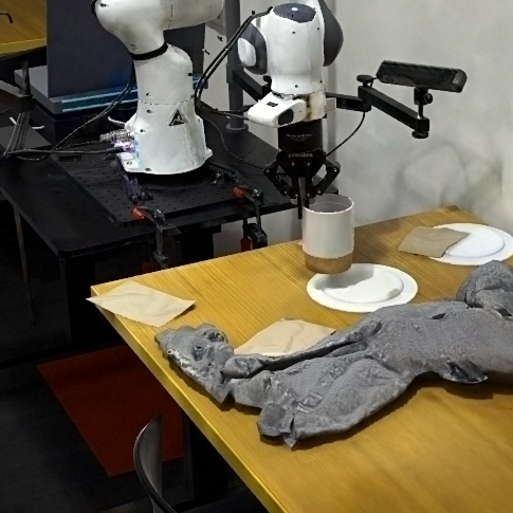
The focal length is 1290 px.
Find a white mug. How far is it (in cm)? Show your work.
Location: (324, 226)
Edges: (327, 193), (327, 273)
Size in pixels = 273 - 193 = 80 px
Actual size ≈ 14.0 cm
Distance from the camera = focal length * actual size / size in pixels = 1290 * 14.0 / 80 = 225.8 cm
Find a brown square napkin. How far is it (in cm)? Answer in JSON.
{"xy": [432, 236], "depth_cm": 238.5}
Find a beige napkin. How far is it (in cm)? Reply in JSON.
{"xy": [130, 306], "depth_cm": 214.8}
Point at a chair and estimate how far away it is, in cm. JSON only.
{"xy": [144, 452], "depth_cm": 173.1}
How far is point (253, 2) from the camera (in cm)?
330.8
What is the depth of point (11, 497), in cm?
297.9
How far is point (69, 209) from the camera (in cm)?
253.0
